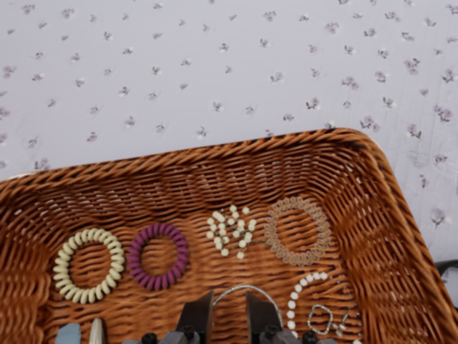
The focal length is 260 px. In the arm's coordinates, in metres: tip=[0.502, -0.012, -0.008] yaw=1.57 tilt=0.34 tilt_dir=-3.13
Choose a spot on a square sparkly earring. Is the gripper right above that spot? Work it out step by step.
Square sparkly earring: at (323, 333)
Where the gripper would land: (229, 291)
Offset right in the picture: about 0.067 m
Offset up in the picture: about -0.027 m
Picture right, in the arm's axes = (cos(yaw), sin(yaw)) = (cos(1.57), sin(1.57)) = (0.001, 1.000)
Picture up, in the arm's axes = (-sin(yaw), cos(yaw)) = (-1.000, 0.001)
Move = offset right * picture right + offset up * picture up = 0.067 * (0.001, 1.000) + (-0.027) * (-1.000, 0.001) = (0.027, 0.067) m
Target = tip + move = (0.502, -0.012) + (0.027, 0.067) = (0.529, 0.055) m
Distance to move = sqrt(0.027^2 + 0.067^2) = 0.072 m
Lined up (within 0.02 m)? 0.072 >= 0.02, so no
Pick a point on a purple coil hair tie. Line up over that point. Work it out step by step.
Purple coil hair tie: at (167, 228)
Where the gripper would land: (229, 291)
Offset right in the picture: about -0.051 m
Offset up in the picture: about 0.047 m
Picture right, in the arm's axes = (cos(yaw), sin(yaw)) = (cos(1.57), sin(1.57)) = (0.001, 1.000)
Picture up, in the arm's axes = (-sin(yaw), cos(yaw)) = (-1.000, 0.001)
Move = offset right * picture right + offset up * picture up = -0.051 * (0.001, 1.000) + 0.047 * (-1.000, 0.001) = (-0.047, -0.051) m
Target = tip + move = (0.502, -0.012) + (-0.047, -0.051) = (0.455, -0.063) m
Distance to move = sqrt((-0.047)^2 + (-0.051)^2) = 0.069 m
Lined up before the move (within 0.02 m)? 0.069 >= 0.02, so no
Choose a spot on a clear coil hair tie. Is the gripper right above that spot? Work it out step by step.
Clear coil hair tie: at (318, 211)
Where the gripper would land: (229, 291)
Offset right in the picture: about 0.074 m
Offset up in the picture: about 0.062 m
Picture right, in the arm's axes = (cos(yaw), sin(yaw)) = (cos(1.57), sin(1.57)) = (0.001, 1.000)
Picture up, in the arm's axes = (-sin(yaw), cos(yaw)) = (-1.000, 0.001)
Move = offset right * picture right + offset up * picture up = 0.074 * (0.001, 1.000) + 0.062 * (-1.000, 0.001) = (-0.062, 0.074) m
Target = tip + move = (0.502, -0.012) + (-0.062, 0.074) = (0.440, 0.062) m
Distance to move = sqrt((-0.062)^2 + 0.074^2) = 0.097 m
Lined up (within 0.02 m)? 0.097 >= 0.02, so no
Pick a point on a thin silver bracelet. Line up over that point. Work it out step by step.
Thin silver bracelet: at (279, 311)
Where the gripper would land: (229, 291)
Offset right in the picture: about 0.037 m
Offset up in the picture: about -0.013 m
Picture right, in the arm's axes = (cos(yaw), sin(yaw)) = (cos(1.57), sin(1.57)) = (0.001, 1.000)
Picture up, in the arm's axes = (-sin(yaw), cos(yaw)) = (-1.000, 0.001)
Move = offset right * picture right + offset up * picture up = 0.037 * (0.001, 1.000) + (-0.013) * (-1.000, 0.001) = (0.013, 0.037) m
Target = tip + move = (0.502, -0.012) + (0.013, 0.037) = (0.515, 0.025) m
Distance to move = sqrt(0.013^2 + 0.037^2) = 0.039 m
Lined up before the move (within 0.02 m)? 0.039 >= 0.02, so no
